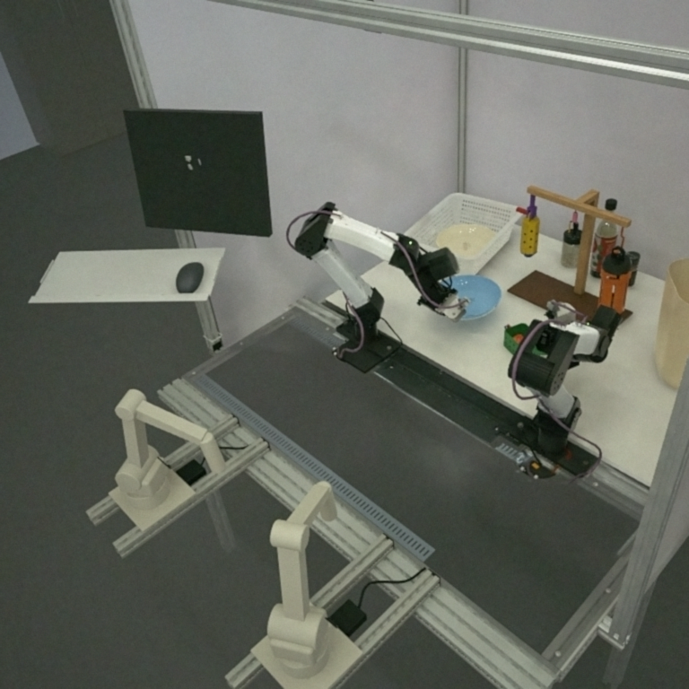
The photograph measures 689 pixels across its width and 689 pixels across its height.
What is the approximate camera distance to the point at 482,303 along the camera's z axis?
1.96 m

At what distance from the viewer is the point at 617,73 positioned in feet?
2.40

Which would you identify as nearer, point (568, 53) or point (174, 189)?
point (568, 53)

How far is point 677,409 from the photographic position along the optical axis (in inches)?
35.23

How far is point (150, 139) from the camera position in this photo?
154.6 cm

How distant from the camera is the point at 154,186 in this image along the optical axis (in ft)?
5.29

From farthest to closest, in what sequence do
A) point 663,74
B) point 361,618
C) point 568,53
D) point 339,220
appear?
point 339,220 → point 361,618 → point 568,53 → point 663,74

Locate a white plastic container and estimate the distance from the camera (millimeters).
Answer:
(478, 262), 2125 millimeters

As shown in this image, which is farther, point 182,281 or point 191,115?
point 182,281

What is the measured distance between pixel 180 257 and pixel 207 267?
3.46 inches

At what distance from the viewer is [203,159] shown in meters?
1.53

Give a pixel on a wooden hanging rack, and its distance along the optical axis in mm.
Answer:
[536, 293], 2046 mm

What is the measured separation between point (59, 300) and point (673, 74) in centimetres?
139.6

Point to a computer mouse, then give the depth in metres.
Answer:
[187, 276], 1.605 metres

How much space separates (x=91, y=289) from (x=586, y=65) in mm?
1278

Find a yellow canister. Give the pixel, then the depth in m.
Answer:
[532, 229], 1.929 m

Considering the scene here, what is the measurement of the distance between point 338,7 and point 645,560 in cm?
95.6

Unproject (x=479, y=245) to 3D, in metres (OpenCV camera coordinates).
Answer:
(0.446, -0.328, 2.279)

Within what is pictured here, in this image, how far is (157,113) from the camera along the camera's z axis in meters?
1.50

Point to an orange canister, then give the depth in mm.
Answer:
(622, 283), 1790 mm

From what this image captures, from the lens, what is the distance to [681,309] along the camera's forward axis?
1565mm

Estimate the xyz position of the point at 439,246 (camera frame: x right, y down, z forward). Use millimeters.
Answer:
(312, -324, 2274)
